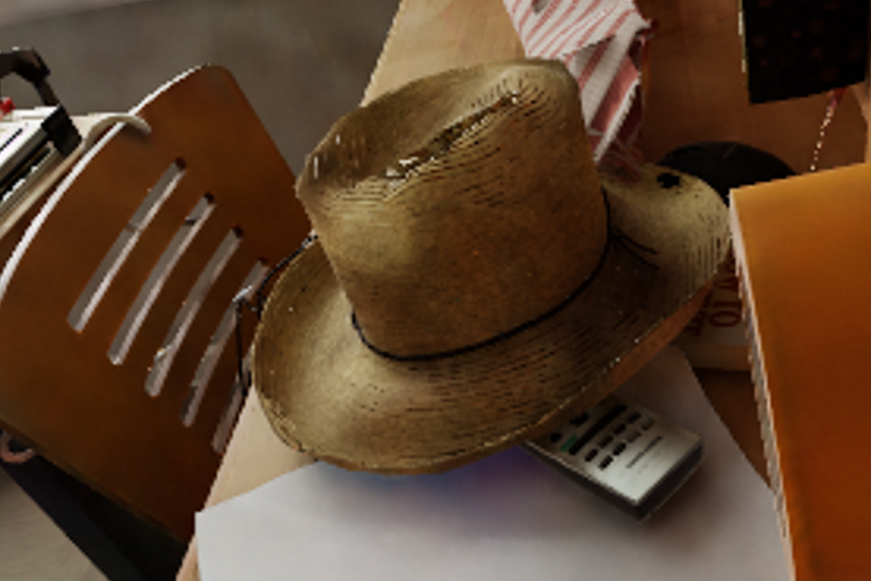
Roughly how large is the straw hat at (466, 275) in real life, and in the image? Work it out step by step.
Real span ≈ 22.8 cm
Edges: (311, 457), (587, 135)
Apparent span = sqrt((587 - 311)^2 + (457 - 135)^2) = 424 px
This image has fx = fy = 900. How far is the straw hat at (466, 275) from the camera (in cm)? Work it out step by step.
Distance = focal length * real span / apparent span = 900 * 22.8 / 424 = 48.4 cm
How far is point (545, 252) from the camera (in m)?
0.46
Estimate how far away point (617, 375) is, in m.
0.44
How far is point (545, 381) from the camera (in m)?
0.47
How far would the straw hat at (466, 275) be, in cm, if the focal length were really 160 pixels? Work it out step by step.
Distance = focal length * real span / apparent span = 160 * 22.8 / 424 = 8.6 cm
